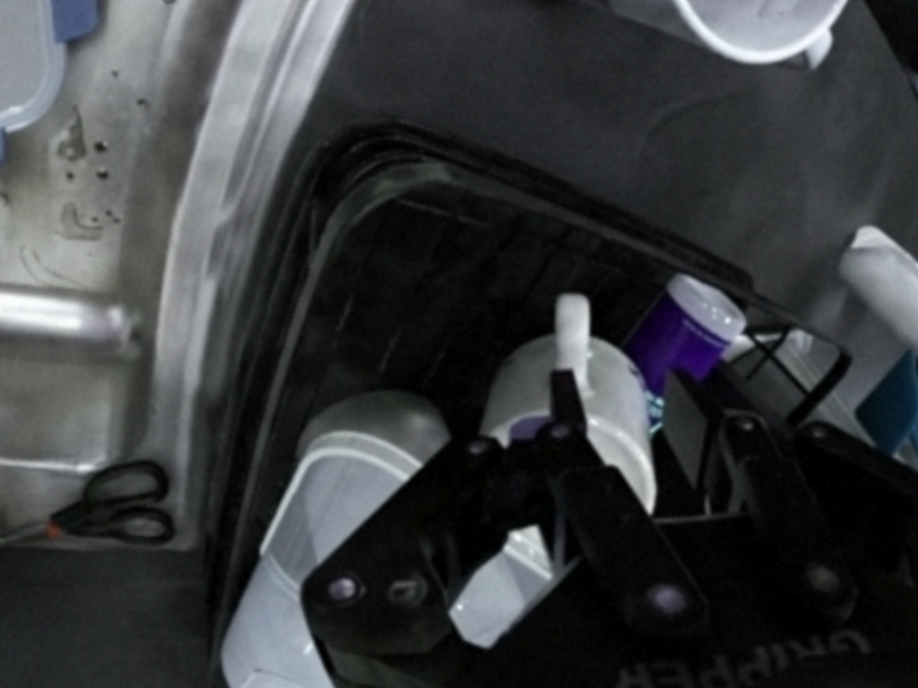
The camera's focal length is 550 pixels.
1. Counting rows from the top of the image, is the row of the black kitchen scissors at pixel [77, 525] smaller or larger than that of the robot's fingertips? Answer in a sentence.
The row number is larger for the black kitchen scissors at pixel [77, 525].
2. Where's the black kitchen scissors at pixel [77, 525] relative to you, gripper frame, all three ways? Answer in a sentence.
I can touch the black kitchen scissors with my fingertips by moving 32.3 cm left, 12.2 cm down and 6.5 cm forward.
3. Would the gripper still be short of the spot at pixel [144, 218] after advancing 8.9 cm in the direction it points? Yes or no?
yes
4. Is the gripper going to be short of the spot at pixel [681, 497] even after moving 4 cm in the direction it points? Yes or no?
yes
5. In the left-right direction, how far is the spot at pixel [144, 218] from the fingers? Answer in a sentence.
The TCP must translate sideways to align with the spot at pixel [144, 218], by 27.6 cm left.
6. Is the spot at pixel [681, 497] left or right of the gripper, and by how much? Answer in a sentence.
Lining my fingers up with the spot at pixel [681, 497] takes a sideways move of 6.9 cm right.
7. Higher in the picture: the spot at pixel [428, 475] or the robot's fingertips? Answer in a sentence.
In the picture, the robot's fingertips appear higher than the spot at pixel [428, 475].
